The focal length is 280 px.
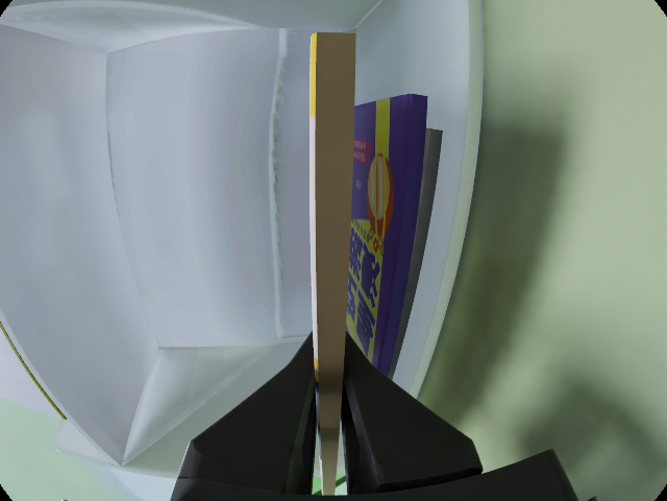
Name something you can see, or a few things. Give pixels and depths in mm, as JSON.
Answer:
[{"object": "yellow edged book", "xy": [324, 217], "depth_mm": 53}]

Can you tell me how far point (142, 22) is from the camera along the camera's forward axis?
13.5 centimetres

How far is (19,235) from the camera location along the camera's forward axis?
4.02 inches

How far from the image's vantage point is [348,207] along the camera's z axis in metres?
0.052

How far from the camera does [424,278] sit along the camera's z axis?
0.145 meters

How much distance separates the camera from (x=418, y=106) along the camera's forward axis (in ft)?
0.360

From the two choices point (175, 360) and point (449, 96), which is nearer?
point (449, 96)

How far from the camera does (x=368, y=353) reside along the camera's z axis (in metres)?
0.193

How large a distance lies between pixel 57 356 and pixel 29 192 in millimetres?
123

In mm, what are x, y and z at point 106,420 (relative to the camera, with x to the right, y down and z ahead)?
(-214, 160, 169)

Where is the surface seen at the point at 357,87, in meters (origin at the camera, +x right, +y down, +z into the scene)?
(0.023, -0.150, 0.228)

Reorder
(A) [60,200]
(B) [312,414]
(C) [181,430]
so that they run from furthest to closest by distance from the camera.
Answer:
(C) [181,430] > (A) [60,200] > (B) [312,414]

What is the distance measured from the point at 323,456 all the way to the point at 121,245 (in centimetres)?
30.1

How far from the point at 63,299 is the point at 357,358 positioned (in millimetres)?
235

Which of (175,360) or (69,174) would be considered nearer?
(69,174)

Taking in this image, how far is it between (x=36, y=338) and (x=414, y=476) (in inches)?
9.29

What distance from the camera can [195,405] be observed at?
255 mm

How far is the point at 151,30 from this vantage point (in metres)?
0.157
